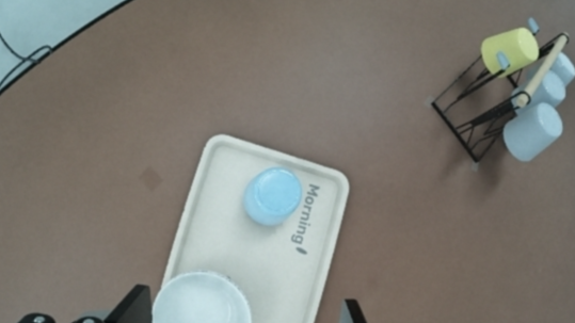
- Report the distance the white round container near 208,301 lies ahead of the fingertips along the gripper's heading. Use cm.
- Estimated 25.2cm.
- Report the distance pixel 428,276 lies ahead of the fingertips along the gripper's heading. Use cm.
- Estimated 32.4cm.
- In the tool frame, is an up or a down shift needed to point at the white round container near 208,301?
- The gripper should go down.
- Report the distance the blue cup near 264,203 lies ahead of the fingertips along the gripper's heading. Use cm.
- Estimated 23.9cm.
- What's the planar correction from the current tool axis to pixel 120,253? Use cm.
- Go 20.7cm left and 8.2cm down.
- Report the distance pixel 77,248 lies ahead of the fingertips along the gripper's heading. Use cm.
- Estimated 26.0cm.
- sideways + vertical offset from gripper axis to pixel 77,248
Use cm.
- Move the gripper 27.4cm left and 7.8cm down.
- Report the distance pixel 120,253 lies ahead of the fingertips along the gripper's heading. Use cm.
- Estimated 27.0cm.
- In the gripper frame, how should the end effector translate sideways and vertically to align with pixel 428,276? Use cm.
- The gripper should go 24.8cm right and 14.4cm down.
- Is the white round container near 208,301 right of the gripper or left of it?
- Going by the photo, left.
